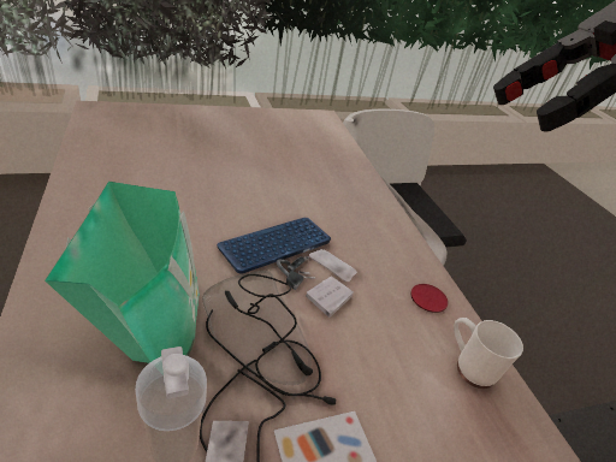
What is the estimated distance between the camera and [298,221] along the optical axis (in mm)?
1159

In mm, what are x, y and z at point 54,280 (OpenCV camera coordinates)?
(-344, 68, 592)

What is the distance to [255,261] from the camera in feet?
3.30

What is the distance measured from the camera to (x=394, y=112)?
73.20 inches

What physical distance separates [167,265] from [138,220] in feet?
0.74

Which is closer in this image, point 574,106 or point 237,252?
point 574,106

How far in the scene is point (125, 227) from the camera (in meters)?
0.82

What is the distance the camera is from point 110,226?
2.500 ft

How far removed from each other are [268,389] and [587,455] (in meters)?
0.94

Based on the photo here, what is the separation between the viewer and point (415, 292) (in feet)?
3.36

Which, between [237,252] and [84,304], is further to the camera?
[237,252]

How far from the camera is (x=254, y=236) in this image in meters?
1.08

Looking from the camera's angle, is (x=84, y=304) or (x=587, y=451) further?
(x=587, y=451)

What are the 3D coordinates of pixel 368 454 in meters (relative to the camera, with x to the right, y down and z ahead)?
(0.099, 0.362, 0.707)

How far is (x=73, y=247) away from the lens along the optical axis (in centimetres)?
65.8

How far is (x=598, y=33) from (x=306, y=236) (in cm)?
71.8

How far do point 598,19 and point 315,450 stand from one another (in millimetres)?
917
